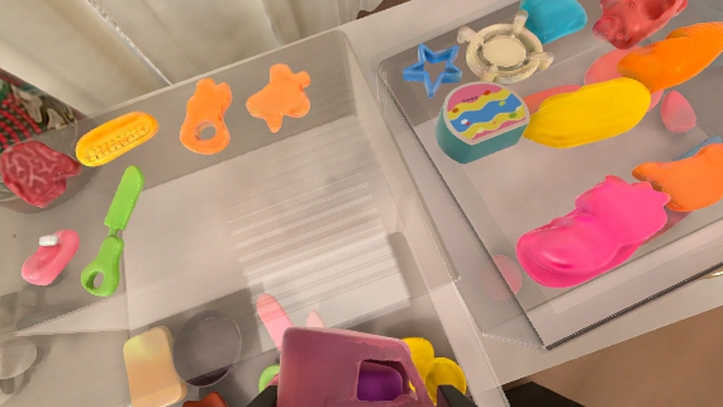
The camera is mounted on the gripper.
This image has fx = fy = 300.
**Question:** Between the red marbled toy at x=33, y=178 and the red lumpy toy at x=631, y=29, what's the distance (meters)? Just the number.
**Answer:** 0.467

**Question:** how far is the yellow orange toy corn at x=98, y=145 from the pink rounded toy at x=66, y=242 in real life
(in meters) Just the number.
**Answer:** 0.082

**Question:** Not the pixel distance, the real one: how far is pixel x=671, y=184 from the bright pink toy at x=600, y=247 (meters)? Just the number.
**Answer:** 0.069

